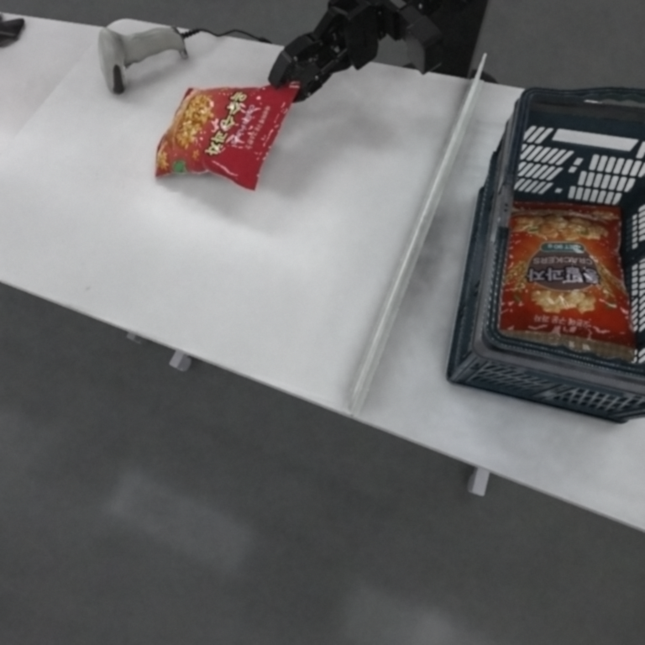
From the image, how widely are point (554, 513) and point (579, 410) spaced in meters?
0.833

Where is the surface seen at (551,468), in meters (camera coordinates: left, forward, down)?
(-0.257, 0.430, 0.164)

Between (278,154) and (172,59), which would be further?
(172,59)

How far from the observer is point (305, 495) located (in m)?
1.136

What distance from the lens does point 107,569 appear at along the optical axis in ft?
3.659

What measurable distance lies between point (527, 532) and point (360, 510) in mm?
456

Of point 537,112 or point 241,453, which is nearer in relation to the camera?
point 537,112

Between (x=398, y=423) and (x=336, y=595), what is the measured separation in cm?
84.6

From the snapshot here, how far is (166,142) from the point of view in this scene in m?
0.601

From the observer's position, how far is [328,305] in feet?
1.732

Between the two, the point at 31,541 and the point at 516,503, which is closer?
the point at 516,503

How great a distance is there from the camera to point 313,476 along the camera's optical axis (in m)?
1.152

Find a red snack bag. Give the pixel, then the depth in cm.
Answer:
[241, 129], 55.1 cm

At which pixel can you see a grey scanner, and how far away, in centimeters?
[143, 47], 69.3 centimeters

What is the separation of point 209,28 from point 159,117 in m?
1.756

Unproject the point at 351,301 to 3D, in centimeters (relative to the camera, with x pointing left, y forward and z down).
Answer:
(-4.0, 52.7, -2.8)

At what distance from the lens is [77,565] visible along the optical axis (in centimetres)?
112.7

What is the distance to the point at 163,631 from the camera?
3.435ft

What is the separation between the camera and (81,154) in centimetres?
67.7

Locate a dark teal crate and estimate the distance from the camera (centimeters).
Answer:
[475,339], 35.6 centimeters

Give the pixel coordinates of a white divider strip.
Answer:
(390,312)
